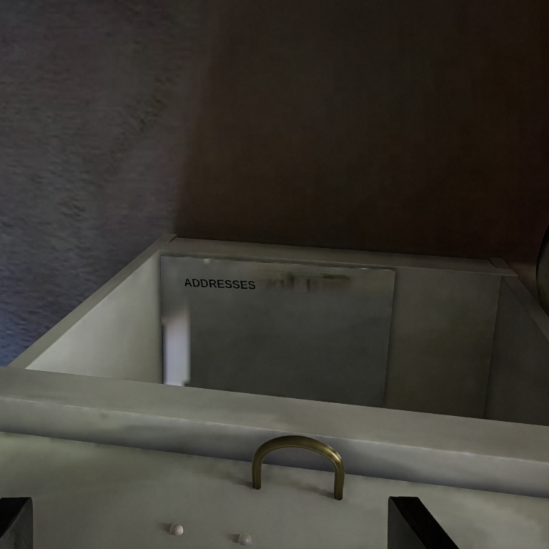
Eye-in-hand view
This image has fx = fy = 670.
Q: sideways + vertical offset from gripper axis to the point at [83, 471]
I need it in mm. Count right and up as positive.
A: [-79, -70]
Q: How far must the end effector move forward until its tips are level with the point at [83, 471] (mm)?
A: 224
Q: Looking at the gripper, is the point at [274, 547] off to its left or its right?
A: right
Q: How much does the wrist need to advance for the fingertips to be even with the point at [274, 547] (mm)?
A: 162
